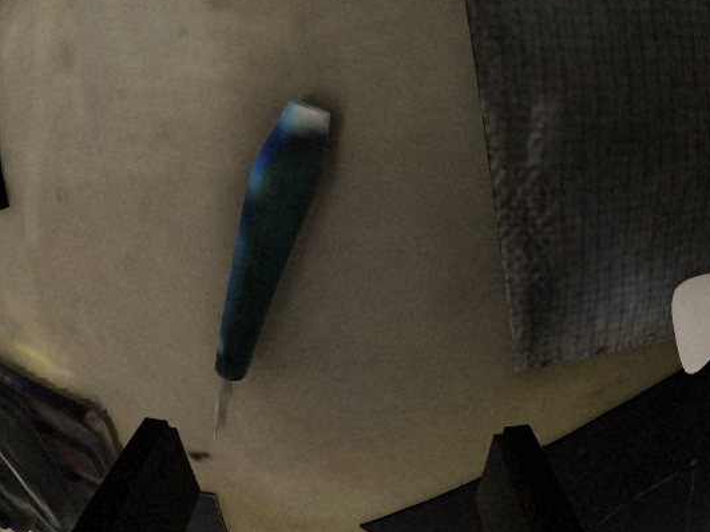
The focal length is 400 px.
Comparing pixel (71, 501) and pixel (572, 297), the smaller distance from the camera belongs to pixel (572, 297).
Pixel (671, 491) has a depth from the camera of 15.1 cm.
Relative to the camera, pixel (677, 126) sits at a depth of 8.3 cm.
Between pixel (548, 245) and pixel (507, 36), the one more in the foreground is pixel (507, 36).
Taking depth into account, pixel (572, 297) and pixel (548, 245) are 2.0 cm apart.
